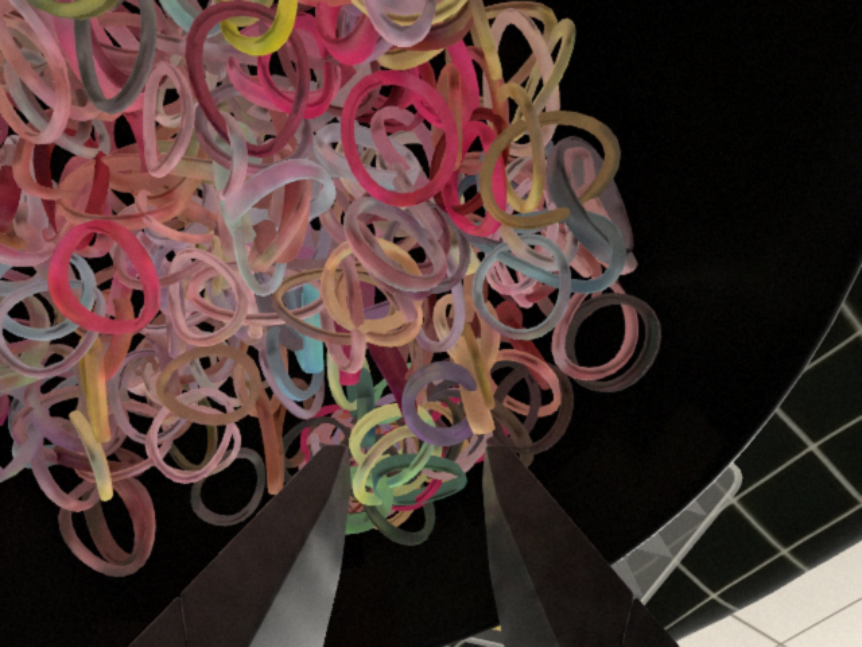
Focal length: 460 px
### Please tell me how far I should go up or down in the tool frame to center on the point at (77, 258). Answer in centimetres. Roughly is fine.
up by 3

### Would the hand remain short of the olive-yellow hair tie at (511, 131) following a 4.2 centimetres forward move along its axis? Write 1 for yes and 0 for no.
0

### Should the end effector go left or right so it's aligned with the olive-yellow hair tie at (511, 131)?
right

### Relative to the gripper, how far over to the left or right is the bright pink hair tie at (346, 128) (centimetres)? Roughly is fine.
left by 1

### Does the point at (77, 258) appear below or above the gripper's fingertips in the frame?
above

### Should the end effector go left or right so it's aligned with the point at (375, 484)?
left

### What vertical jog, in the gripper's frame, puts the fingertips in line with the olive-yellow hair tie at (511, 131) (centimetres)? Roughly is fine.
up by 6

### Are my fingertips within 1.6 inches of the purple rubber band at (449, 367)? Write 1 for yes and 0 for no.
1

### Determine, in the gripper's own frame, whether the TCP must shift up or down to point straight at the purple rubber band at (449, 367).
up

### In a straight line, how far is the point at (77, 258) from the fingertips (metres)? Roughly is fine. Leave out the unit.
0.09

